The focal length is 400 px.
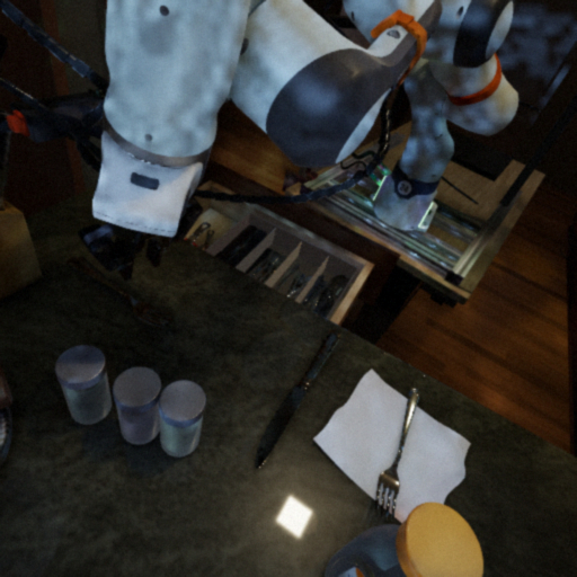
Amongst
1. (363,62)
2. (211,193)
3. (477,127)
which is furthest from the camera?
(477,127)

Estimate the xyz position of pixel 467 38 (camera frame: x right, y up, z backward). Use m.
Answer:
(0.237, 0.332, -0.528)

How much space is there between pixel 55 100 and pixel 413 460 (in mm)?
537

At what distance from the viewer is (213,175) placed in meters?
0.947

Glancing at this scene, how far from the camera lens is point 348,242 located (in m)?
0.873

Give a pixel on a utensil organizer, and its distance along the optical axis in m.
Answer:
(289, 242), 0.919 m

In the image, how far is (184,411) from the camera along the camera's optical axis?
373 millimetres

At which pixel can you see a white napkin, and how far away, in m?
(345, 437), 0.487 m

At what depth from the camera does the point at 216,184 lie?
0.951 meters

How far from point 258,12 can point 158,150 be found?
124 millimetres

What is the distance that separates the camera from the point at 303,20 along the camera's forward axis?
29.3 centimetres

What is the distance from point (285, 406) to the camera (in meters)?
0.495

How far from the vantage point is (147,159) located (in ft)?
1.008

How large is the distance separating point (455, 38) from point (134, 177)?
1.597 feet

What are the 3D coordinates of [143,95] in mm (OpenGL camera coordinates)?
(-96, 128, -264)

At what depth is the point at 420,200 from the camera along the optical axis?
3.312 ft

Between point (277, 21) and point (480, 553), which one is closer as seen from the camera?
point (480, 553)

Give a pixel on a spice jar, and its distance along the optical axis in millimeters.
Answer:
[99, 404], 414 millimeters

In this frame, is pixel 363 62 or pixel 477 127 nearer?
pixel 363 62

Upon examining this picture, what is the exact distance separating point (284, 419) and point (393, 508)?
0.498 ft

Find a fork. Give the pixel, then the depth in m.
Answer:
(384, 479), 0.458 m
